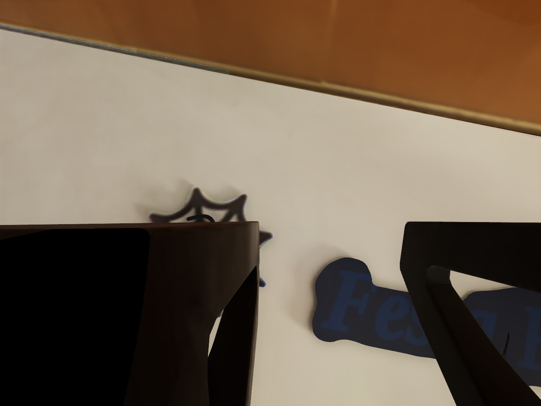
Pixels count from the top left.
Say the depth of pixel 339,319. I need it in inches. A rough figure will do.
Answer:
Around 5 in
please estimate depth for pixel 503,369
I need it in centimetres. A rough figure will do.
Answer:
Around 6 cm
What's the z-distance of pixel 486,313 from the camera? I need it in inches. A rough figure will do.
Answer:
Around 5 in
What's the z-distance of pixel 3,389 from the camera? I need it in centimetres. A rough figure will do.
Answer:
Around 3 cm
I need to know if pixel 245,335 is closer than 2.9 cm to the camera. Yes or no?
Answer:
No
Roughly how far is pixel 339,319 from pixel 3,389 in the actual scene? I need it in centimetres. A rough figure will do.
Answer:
Around 13 cm
